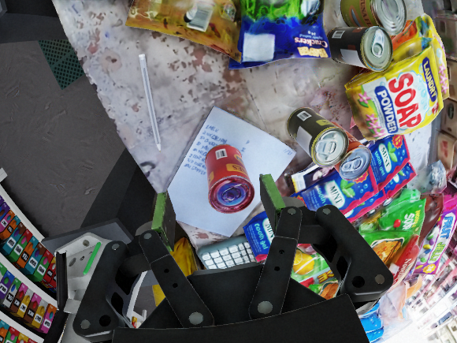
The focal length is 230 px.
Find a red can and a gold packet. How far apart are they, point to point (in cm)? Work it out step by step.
Red can: pixel (238, 190), depth ≈ 25.3 cm
Gold packet: pixel (191, 1), depth ≈ 20.2 cm
Difference in the image plane ≈ 20.9 cm
Depth difference = 25.3 - 20.2 = 5.1 cm
Total distance = √(difference in the image plane² + depth difference²) = √(20.9² + 5.1²) = 21.5 cm
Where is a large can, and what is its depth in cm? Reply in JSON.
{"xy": [385, 8], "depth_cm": 18.0}
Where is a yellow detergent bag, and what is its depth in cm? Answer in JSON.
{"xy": [411, 85], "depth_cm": 19.8}
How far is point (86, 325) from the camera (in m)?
0.066
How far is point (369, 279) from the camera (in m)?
0.065
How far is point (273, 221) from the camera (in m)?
0.129
